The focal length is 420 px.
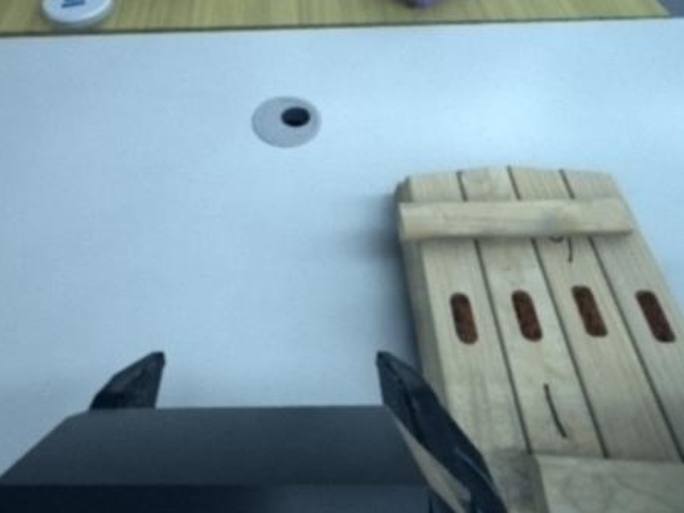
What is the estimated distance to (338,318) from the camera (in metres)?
0.280

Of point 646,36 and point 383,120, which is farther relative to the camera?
point 646,36

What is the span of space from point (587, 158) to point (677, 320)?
0.156 m

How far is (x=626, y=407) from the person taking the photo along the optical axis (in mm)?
237

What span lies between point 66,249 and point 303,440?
31.1cm

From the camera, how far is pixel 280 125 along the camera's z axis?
350 millimetres

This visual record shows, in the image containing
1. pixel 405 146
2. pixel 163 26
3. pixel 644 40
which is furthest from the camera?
pixel 644 40

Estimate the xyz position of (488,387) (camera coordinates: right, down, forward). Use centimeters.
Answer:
(7.1, 6.5, 23.2)

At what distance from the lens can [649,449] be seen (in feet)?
0.752

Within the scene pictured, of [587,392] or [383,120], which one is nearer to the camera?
[587,392]

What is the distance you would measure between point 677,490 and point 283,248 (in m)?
0.225

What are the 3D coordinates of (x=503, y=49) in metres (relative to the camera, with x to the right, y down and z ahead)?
(0.155, -0.207, 0.426)

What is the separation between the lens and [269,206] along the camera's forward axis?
0.313 metres

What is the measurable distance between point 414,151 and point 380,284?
0.126 m

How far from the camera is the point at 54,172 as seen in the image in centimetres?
30.5

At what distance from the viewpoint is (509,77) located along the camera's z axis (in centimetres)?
40.7

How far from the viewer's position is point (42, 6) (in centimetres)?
38.4
